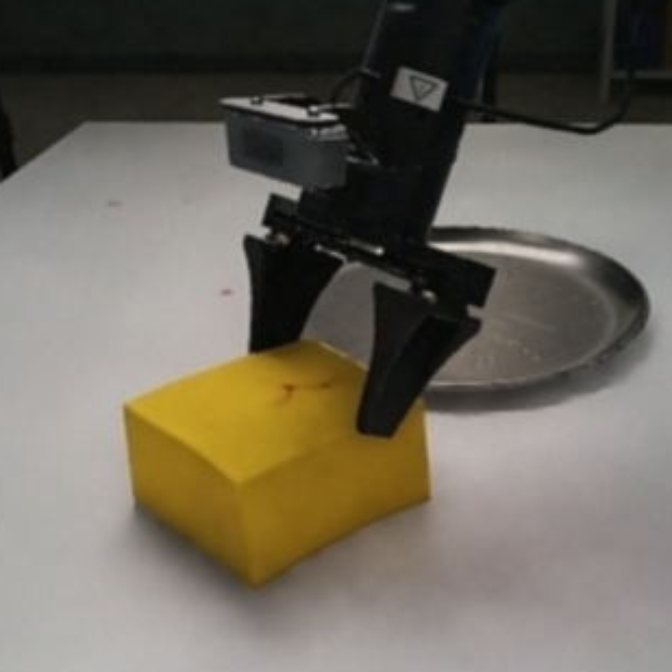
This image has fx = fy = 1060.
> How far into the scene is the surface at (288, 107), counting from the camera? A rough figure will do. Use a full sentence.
The surface at (288, 107) lies at roughly 0.48 meters from the camera.
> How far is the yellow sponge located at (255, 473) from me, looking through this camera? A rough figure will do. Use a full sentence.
From the look of it, the yellow sponge located at (255, 473) is 0.47 meters from the camera.
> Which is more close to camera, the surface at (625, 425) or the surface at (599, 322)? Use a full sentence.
Of the surface at (625, 425) and the surface at (599, 322), the lower depth value goes to the surface at (625, 425).
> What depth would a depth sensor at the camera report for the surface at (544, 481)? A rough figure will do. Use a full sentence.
The surface at (544, 481) sits 0.56 meters from the camera.
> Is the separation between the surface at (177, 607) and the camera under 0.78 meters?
Yes.
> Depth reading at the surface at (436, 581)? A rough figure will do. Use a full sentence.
The depth of the surface at (436, 581) is 0.49 meters.
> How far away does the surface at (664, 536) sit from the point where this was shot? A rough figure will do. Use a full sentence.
In this image, the depth of the surface at (664, 536) is roughly 0.51 meters.
